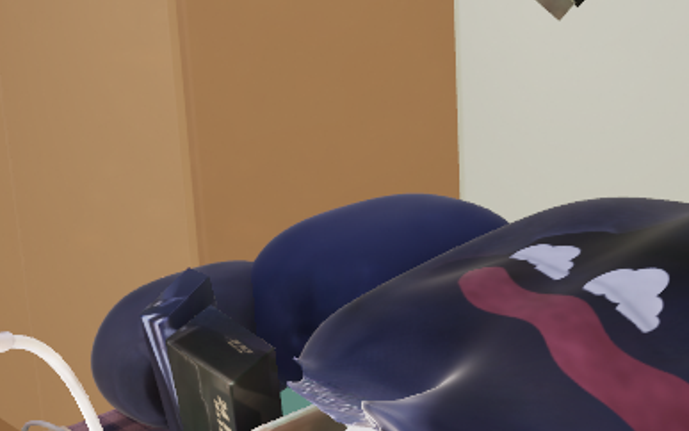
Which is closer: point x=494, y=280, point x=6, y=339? point x=6, y=339
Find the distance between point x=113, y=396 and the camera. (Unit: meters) approximately 0.874 m
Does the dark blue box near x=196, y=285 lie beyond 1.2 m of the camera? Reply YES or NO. NO
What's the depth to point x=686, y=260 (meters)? approximately 0.703 m
